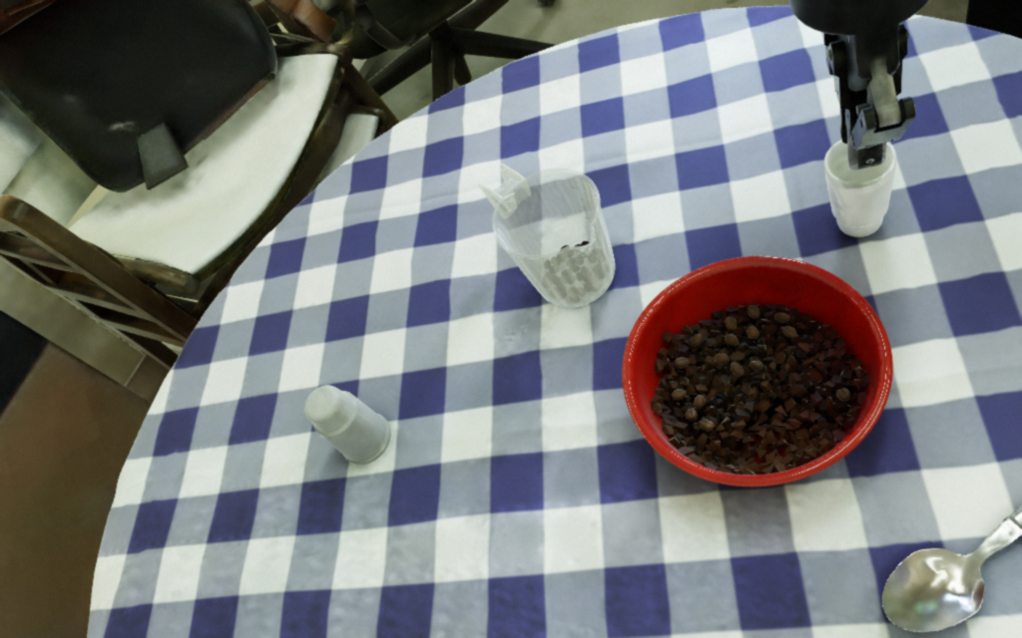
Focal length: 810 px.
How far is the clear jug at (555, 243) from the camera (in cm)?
62.9
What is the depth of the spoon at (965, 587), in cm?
42.9
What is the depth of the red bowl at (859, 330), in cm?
48.4
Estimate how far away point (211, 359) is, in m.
0.76
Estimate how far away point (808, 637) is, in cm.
46.6
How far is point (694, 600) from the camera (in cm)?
49.8
